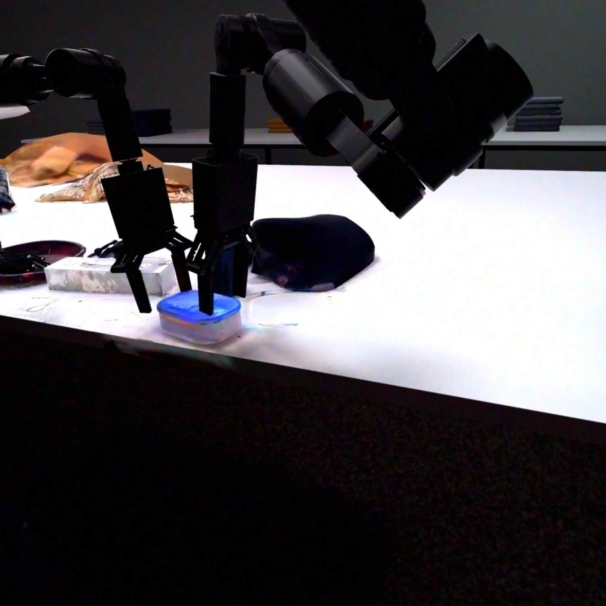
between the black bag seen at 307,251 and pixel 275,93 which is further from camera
The black bag seen at 307,251.
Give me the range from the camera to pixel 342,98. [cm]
50.9 centimetres.
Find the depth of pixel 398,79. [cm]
36.3 centimetres.
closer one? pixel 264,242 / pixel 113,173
Pixel 264,242.
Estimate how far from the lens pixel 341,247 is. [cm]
108.1 centimetres.
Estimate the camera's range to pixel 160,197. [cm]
82.3 centimetres.
